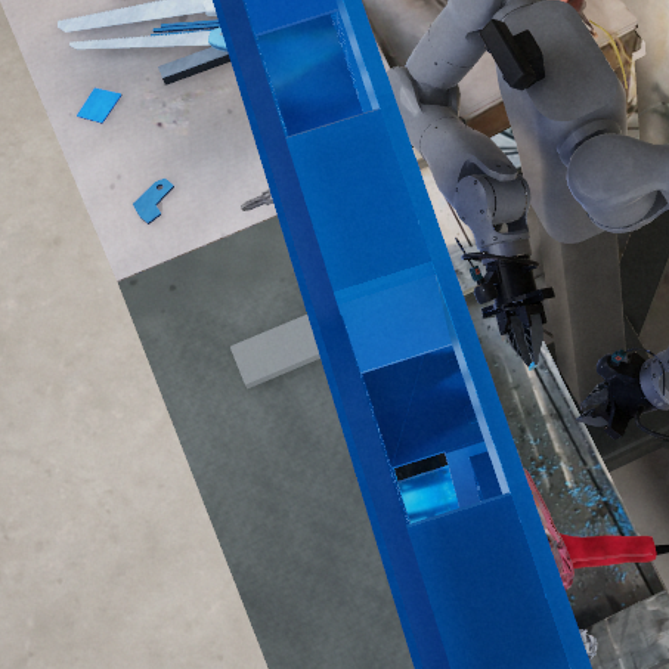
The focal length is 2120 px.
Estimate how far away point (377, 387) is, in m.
2.614
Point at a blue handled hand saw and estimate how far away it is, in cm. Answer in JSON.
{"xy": [142, 42], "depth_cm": 372.7}
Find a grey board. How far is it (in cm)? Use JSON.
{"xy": [268, 350], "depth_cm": 343.7}
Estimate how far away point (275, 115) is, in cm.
230.5
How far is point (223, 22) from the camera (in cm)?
232.8
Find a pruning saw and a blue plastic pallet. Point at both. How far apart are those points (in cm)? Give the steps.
Pruning saw: at (130, 15), depth ≈ 378.5 cm
Blue plastic pallet: at (325, 120), depth ≈ 280.4 cm
Difference across the image ≈ 47.6 cm
Depth difference = 378.5 - 280.4 = 98.1 cm
Distance = √(difference across the image² + depth difference²) = √(47.6² + 98.1²) = 109.0 cm
